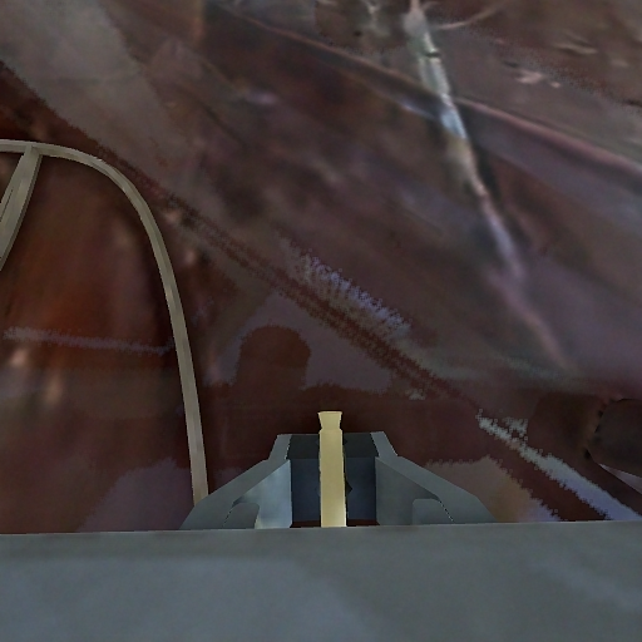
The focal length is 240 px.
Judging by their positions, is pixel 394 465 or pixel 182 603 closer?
pixel 182 603

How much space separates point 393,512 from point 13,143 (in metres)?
0.230

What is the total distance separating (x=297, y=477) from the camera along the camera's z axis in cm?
6.7

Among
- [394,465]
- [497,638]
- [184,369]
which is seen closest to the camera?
[497,638]

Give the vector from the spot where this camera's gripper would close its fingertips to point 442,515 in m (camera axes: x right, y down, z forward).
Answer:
(0.019, -0.010, -0.041)

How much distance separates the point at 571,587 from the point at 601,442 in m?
0.104

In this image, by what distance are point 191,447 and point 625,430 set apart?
0.526ft

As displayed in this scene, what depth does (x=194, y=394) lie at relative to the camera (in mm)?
96

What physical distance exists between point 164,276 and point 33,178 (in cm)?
9.3

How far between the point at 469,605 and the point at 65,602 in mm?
43

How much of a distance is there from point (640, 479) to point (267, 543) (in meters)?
0.121

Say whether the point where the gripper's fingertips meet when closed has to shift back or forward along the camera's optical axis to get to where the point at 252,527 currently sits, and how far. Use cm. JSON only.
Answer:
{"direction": "back", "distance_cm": 4.2}

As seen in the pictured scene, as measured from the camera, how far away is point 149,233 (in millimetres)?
109

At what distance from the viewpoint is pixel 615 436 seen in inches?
3.46

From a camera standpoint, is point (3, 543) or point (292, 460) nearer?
point (3, 543)

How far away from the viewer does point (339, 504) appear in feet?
0.240

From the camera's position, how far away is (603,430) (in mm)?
92

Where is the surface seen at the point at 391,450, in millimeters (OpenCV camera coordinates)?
(21, 38, 69)

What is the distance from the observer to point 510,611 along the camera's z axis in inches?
0.94

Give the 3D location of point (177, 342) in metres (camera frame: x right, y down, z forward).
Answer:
(-0.060, 0.009, 0.099)

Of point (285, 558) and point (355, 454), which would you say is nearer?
point (285, 558)

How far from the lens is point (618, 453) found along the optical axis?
8.4 cm

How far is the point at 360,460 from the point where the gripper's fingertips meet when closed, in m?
0.022

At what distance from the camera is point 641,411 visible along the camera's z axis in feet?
0.282

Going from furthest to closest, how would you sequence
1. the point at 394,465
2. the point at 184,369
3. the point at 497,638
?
the point at 184,369
the point at 394,465
the point at 497,638

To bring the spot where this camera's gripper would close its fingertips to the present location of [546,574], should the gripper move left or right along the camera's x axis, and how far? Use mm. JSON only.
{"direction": "right", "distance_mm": 22}

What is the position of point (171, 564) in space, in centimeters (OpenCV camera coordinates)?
(-1.9, 3.0, 2.9)
